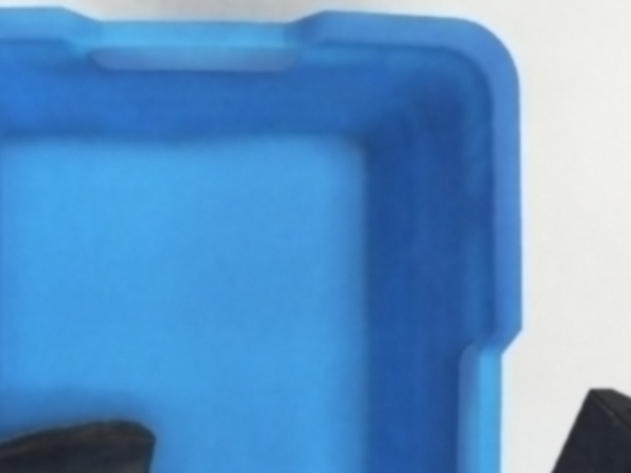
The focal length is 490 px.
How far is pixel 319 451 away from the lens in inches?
10.27

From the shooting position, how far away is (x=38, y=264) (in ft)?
0.71

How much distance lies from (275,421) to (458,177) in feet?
0.48

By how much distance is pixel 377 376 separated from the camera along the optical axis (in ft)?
0.85

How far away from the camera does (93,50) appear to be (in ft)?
0.54

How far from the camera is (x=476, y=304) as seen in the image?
208mm

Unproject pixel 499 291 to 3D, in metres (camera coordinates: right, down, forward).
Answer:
(0.062, 0.021, 0.201)

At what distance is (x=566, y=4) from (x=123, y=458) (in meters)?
0.32

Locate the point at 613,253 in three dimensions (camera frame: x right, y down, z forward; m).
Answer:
(0.150, 0.010, 0.311)

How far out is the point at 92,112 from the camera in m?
0.20

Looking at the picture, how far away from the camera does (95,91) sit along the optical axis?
0.19 meters

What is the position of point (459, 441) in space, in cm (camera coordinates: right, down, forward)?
(5.1, 8.0, 20.8)

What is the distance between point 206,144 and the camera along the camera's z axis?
24.2cm

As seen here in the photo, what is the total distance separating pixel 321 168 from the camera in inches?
10.24

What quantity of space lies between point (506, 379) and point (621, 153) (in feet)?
0.44
